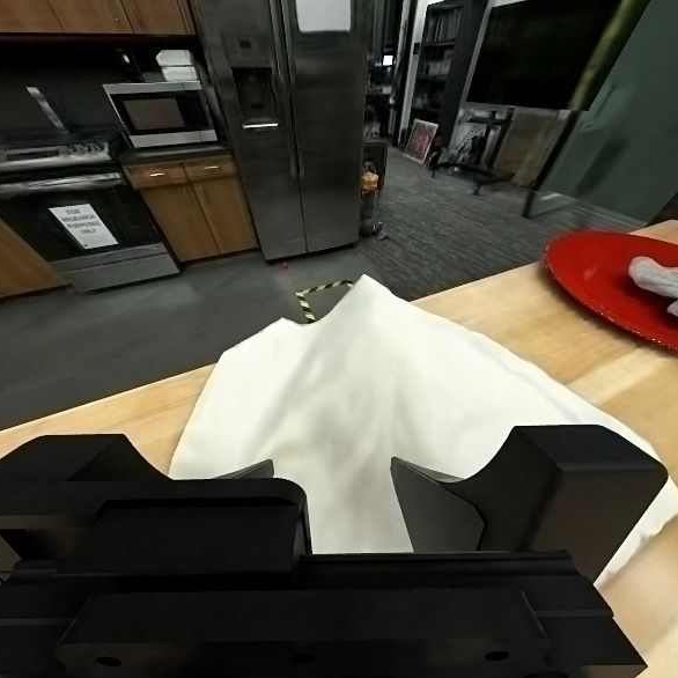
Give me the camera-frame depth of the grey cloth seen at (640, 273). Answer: About 32 cm
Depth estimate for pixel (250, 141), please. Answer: About 146 cm
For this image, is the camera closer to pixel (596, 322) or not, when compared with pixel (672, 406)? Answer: No
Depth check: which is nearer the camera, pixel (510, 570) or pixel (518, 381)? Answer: Pixel (510, 570)
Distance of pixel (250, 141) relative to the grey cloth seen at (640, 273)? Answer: About 191 cm
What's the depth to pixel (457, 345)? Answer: About 21 cm
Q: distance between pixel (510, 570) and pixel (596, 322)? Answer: About 40 cm
